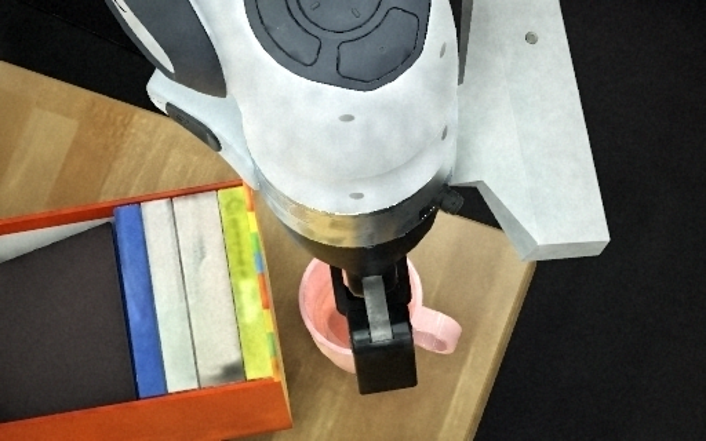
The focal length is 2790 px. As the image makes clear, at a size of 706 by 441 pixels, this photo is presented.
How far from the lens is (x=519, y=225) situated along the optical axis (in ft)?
3.823

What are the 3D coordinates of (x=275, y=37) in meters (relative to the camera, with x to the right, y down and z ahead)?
(-0.028, -0.066, 1.010)

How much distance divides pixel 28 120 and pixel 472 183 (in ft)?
1.313

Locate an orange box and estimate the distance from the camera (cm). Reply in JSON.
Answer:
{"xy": [171, 415], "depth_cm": 138.3}

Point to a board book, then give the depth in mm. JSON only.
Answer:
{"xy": [189, 218], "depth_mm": 1386}

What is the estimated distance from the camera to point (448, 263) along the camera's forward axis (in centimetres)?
147.1

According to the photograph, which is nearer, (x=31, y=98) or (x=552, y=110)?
(x=552, y=110)

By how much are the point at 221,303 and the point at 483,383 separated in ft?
0.524

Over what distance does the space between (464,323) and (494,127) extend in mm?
297

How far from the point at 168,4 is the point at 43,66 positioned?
46.19 inches

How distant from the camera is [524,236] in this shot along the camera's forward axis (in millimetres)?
1166

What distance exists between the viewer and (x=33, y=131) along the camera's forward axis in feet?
4.933

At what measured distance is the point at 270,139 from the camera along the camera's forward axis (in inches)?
42.11

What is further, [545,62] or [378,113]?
[545,62]

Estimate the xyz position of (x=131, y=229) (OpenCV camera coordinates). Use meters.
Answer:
(-0.110, 0.004, 1.386)

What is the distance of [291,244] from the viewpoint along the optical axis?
147.7 cm

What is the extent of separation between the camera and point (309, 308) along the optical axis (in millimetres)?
1416

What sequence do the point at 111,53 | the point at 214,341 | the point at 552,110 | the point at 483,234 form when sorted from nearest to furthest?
the point at 552,110, the point at 214,341, the point at 483,234, the point at 111,53

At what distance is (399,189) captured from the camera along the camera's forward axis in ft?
3.657
